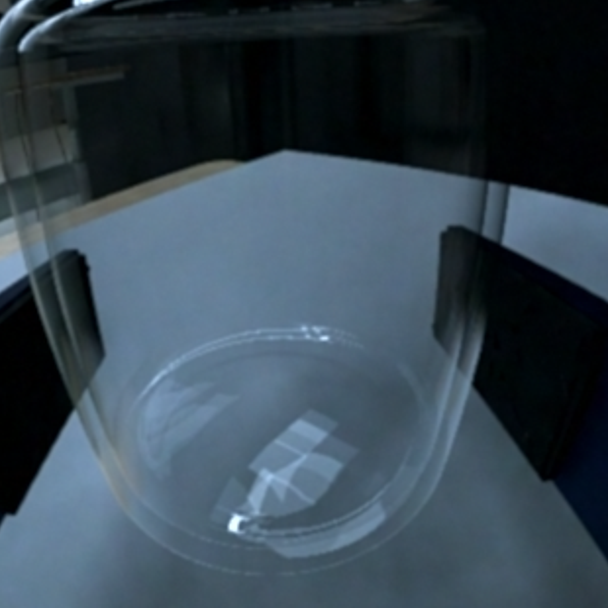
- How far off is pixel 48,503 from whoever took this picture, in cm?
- Approximately 8.9 cm.
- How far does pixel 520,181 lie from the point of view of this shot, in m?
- Maybe 1.017 m.
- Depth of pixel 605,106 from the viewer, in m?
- Roughly 0.787 m.
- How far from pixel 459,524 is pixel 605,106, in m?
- Roughly 1.090 m in a straight line.
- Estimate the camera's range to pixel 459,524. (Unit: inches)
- About 3.5 in from the camera.
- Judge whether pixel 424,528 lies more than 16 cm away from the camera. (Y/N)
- N.
